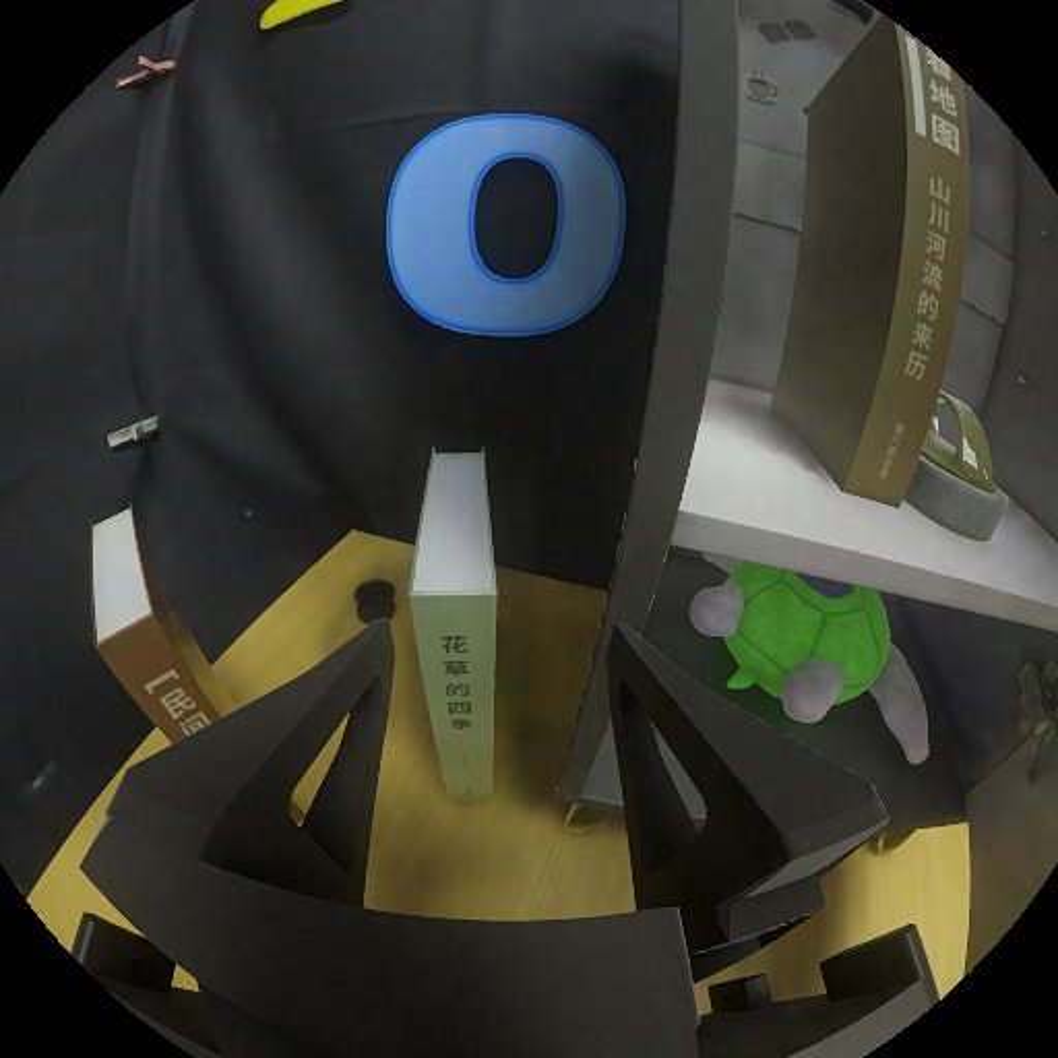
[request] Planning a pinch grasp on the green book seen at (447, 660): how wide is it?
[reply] Around 1.6 inches
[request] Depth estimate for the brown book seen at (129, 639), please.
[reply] Around 5.8 inches
